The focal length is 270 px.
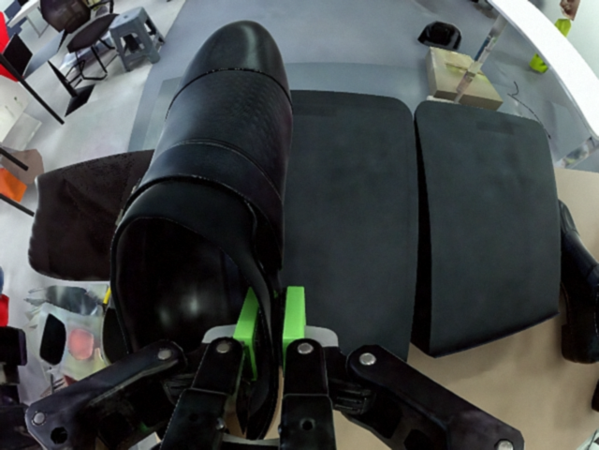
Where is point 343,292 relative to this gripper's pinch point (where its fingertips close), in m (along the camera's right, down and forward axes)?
(0.048, 0.019, 0.097)

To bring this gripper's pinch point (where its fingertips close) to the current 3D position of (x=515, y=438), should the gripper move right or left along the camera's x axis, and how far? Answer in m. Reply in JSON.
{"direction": "right", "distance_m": 0.062}

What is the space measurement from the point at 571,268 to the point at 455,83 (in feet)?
5.497

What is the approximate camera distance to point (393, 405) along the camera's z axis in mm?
67

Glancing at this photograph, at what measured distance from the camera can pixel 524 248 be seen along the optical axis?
0.222m

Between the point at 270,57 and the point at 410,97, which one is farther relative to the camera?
the point at 410,97

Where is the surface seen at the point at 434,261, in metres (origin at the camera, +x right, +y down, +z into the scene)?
(0.122, 0.033, 0.220)

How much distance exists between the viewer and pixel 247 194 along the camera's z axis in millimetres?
90

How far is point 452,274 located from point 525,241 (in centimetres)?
11.1

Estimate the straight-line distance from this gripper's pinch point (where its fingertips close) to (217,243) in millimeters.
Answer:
58

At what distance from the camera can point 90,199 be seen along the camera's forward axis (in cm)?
54.4

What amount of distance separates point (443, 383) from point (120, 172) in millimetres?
732

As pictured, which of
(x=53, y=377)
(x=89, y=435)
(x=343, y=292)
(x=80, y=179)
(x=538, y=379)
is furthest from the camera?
(x=53, y=377)

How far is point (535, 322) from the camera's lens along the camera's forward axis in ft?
0.697

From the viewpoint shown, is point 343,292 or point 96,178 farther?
point 96,178

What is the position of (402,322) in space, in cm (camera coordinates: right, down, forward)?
(9.2, 8.7, 21.6)

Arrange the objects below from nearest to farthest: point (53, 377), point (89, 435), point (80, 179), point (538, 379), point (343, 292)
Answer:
point (89, 435)
point (343, 292)
point (538, 379)
point (80, 179)
point (53, 377)

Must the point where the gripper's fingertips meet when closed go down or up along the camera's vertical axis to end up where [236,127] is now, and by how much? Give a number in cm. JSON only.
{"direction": "up", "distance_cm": 8.0}

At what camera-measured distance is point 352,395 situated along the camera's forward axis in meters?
0.068

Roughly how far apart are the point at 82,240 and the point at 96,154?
1202 millimetres

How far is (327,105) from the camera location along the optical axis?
8.88 inches

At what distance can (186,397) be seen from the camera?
0.051 m

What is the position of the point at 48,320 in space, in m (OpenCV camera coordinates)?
(-0.771, 0.291, 0.526)

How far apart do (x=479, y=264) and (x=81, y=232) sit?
0.872 meters

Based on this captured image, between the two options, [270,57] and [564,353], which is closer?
[270,57]

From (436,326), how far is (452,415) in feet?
0.656

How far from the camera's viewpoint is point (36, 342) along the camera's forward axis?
923 millimetres
